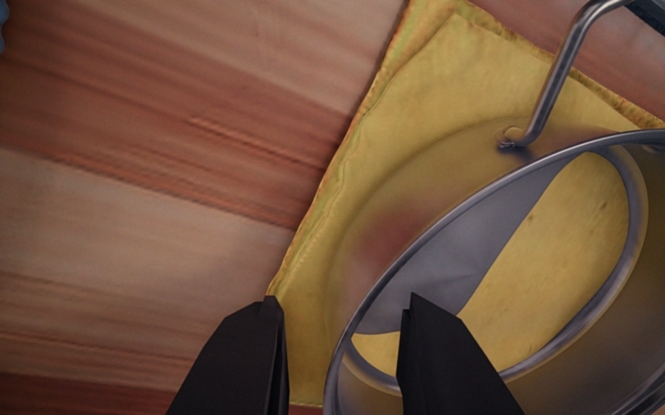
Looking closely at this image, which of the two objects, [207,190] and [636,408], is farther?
[636,408]

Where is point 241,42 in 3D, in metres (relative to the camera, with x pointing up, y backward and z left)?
(0.031, -0.084, 0.017)

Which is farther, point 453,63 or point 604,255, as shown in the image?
point 604,255

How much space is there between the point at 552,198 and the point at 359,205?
0.050 metres

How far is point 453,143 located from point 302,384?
0.077 meters

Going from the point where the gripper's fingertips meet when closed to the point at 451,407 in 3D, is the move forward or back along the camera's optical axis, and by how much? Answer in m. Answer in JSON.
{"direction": "back", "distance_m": 0.030}

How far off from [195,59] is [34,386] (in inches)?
3.66

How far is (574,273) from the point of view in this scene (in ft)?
0.413

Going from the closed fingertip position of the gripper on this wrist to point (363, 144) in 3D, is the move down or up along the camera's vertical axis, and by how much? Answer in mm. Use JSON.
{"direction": "up", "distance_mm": 43}

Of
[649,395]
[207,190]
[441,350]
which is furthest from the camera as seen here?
[649,395]

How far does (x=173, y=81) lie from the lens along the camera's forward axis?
0.278 ft

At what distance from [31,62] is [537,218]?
11.4 cm

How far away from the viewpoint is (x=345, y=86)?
0.092m

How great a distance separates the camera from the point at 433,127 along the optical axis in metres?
0.095

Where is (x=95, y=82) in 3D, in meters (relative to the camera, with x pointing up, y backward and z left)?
(0.023, -0.082, 0.043)

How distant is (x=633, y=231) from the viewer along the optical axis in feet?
0.397

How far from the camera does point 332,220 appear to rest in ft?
0.331

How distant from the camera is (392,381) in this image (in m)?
0.131

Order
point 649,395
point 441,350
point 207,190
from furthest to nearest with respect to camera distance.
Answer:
point 649,395 → point 207,190 → point 441,350

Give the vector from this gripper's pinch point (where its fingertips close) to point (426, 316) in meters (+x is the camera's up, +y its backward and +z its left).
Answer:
(0.009, 0.014, -0.015)

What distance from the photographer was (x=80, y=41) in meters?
0.078

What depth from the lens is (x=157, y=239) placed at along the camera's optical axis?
0.329 ft

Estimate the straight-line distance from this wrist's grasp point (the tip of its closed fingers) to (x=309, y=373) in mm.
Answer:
31

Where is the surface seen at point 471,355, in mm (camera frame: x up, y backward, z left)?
(-25, -76, -23)

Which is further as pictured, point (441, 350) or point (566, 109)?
point (566, 109)

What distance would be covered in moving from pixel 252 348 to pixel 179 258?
0.036 m
